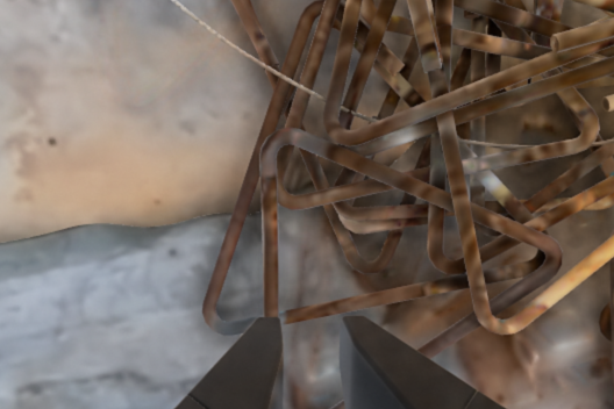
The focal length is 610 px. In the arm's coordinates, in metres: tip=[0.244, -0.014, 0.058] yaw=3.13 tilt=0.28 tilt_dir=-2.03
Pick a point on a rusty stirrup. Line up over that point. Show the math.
Rusty stirrup: at (213, 289)
Spot straight below the gripper: (240, 252)
Error right in the picture ~ -0.011 m
Error up in the picture ~ -0.012 m
Picture right, in the arm's axes = (cos(yaw), sin(yaw)) = (cos(3.13), sin(3.13)) = (-1.000, 0.012)
Picture up, in the arm's axes = (-sin(yaw), cos(yaw)) = (-0.012, -1.000)
Move = error right * picture right + error up * picture up = -0.011 * (-1.000, 0.012) + (-0.012) * (-0.012, -1.000) = (0.011, 0.012) m
Goal = tip + move = (0.244, -0.014) + (0.011, 0.012) = (0.255, -0.002) m
Distance to move = sqrt(0.011**2 + 0.012**2) = 0.016 m
Lined up before the move (within 0.02 m)? 0.016 < 0.02, so yes
